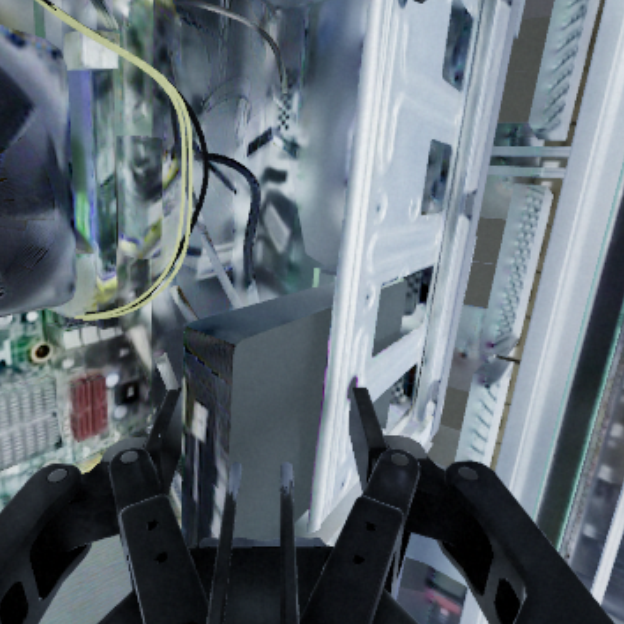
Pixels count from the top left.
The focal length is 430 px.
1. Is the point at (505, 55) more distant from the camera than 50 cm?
No.
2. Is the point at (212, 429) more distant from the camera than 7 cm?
Yes.
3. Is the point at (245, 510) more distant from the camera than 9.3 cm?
Yes.
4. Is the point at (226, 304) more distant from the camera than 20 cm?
Yes.
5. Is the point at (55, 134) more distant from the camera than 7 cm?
Yes.
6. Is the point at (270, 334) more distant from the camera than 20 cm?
No.
